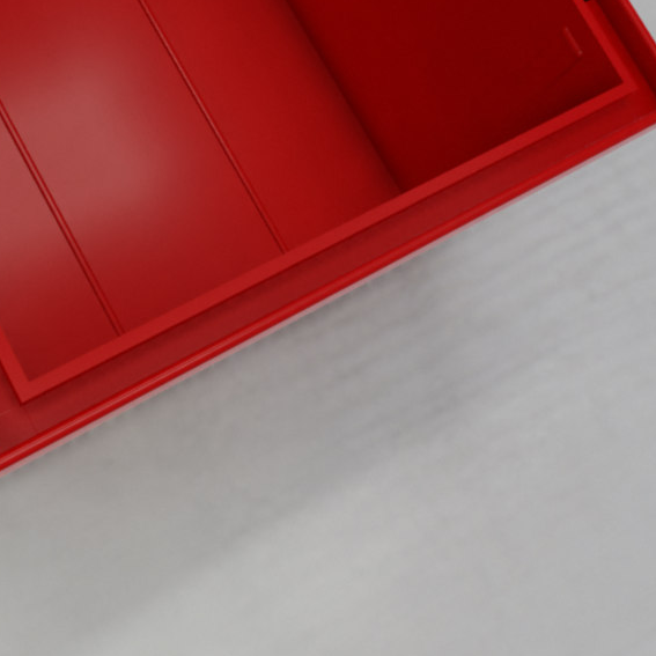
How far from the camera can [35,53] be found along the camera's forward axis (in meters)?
0.232

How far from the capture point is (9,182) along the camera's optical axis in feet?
0.734

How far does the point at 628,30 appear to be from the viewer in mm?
192

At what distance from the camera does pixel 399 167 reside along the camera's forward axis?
24.8cm

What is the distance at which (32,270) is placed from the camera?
221mm

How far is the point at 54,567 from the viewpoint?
0.212 m

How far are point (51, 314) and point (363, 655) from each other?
85 millimetres

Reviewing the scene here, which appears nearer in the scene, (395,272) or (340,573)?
(340,573)

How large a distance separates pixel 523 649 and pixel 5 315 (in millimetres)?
116

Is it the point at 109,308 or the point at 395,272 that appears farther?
the point at 395,272

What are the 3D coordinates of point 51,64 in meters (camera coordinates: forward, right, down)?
(0.233, -0.055, -0.053)

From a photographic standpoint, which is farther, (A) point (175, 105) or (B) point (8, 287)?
(A) point (175, 105)

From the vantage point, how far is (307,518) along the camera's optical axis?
23.0cm

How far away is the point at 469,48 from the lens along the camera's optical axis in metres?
0.214

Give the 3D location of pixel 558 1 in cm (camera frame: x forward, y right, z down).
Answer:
(19.1, 3.7, -5.2)

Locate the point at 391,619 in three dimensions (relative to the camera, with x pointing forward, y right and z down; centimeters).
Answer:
(23.0, 1.1, 5.4)

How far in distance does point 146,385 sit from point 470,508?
11.0 centimetres

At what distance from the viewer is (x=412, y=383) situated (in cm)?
24.4

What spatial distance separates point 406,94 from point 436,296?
43mm

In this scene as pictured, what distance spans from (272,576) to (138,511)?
2.7 centimetres

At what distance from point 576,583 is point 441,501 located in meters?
0.031
